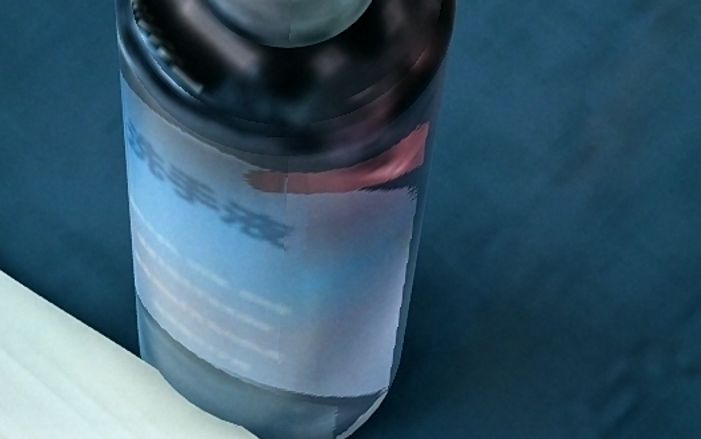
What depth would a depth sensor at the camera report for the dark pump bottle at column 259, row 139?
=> 15.0 inches
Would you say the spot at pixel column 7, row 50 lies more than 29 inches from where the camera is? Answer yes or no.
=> no
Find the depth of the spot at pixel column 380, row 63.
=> 15.0 inches
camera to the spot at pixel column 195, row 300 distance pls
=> 17.3 inches
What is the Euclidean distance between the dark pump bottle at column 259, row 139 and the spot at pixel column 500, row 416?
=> 5.4 inches
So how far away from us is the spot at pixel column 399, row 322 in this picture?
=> 18.6 inches
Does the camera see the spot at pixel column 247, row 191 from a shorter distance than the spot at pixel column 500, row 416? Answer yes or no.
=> yes
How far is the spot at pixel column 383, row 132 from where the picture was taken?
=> 15.2 inches
